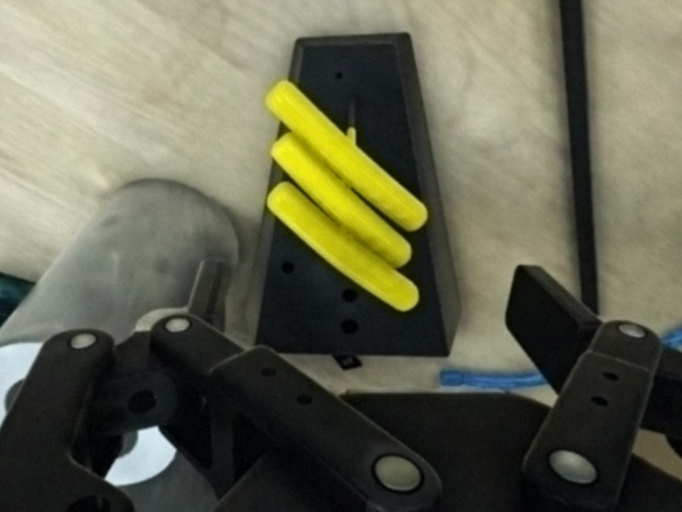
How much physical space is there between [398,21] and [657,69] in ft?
0.448

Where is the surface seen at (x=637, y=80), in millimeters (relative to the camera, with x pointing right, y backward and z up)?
(155, -292, 93)

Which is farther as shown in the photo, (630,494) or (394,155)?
(394,155)

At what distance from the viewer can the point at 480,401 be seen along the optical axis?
0.097m

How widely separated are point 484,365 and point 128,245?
0.280 metres

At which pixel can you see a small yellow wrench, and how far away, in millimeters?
[396,286], 220 millimeters

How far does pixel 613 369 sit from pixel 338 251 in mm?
120

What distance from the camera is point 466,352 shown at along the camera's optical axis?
0.407m

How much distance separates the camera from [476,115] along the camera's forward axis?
0.995ft

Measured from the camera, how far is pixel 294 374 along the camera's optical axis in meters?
0.089

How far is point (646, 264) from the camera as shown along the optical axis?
35.9cm

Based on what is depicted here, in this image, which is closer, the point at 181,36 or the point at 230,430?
the point at 230,430

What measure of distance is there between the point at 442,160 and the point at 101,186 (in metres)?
0.218

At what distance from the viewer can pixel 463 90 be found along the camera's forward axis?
0.295 m

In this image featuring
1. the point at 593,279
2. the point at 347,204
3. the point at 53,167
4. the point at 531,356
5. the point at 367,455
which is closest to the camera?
the point at 367,455

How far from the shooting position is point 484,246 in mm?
353

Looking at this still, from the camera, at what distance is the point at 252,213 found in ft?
1.118

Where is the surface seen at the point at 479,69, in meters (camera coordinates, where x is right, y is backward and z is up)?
(0.073, -0.289, 0.100)
